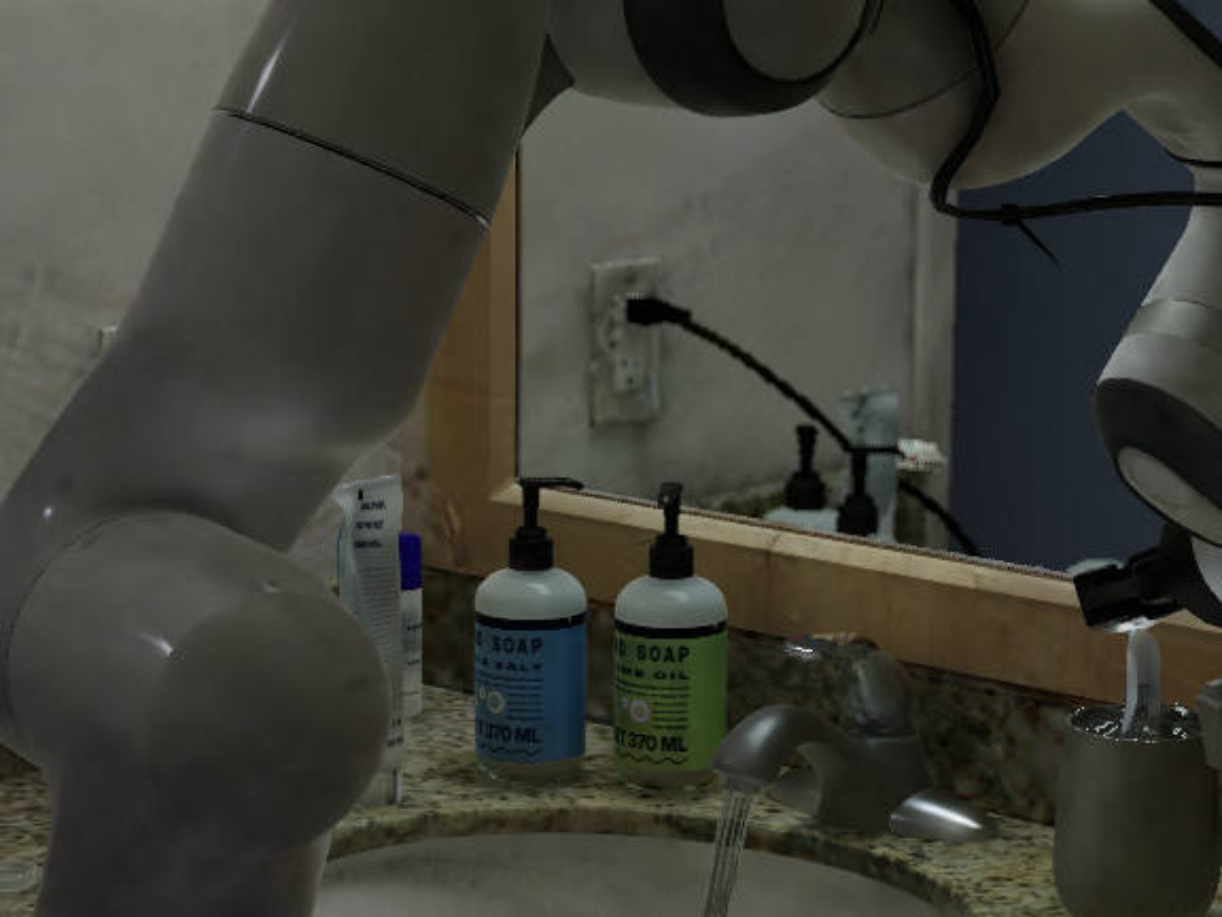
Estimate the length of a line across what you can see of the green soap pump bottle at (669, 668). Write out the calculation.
Actual span ~ 12.7 cm
Edge pixels: (667, 791), (672, 579)
Span in the image = sqrt((672 - 667)**2 + (791 - 579)**2) = 212 px
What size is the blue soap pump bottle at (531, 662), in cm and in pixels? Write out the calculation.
Actual span ~ 12.8 cm
Edge pixels: (531, 571), (531, 783)
Span in the image = 783 - 571 = 212 px
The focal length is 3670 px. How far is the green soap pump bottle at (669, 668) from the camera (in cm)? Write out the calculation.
Depth = focal length * actual span / span in the image = 3670 * 12.7 / 212 = 219.9 cm
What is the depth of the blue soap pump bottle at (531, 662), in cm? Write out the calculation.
Depth = focal length * actual span / span in the image = 3670 * 12.8 / 212 = 221.6 cm
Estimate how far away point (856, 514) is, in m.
2.224
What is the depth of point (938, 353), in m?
2.169
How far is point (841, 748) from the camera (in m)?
2.100
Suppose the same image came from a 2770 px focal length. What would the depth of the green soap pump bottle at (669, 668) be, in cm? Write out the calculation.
Depth = focal length * actual span / span in the image = 2770 * 12.7 / 212 = 165.9 cm
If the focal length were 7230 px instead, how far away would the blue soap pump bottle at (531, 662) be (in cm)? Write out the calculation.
Depth = focal length * actual span / span in the image = 7230 * 12.8 / 212 = 436.5 cm
